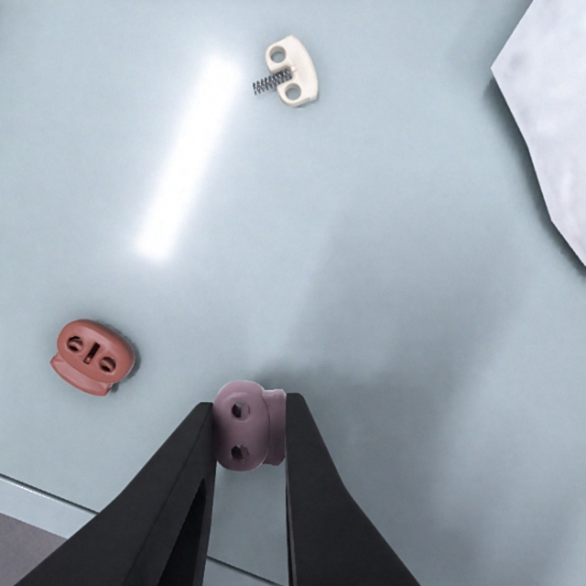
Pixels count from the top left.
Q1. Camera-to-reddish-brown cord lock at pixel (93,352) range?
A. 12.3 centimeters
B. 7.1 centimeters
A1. A

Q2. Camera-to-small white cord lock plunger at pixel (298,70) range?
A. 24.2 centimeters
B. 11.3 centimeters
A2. B

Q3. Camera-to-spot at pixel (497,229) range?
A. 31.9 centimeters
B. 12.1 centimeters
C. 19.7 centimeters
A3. B

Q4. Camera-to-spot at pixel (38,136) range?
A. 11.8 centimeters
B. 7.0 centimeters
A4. A

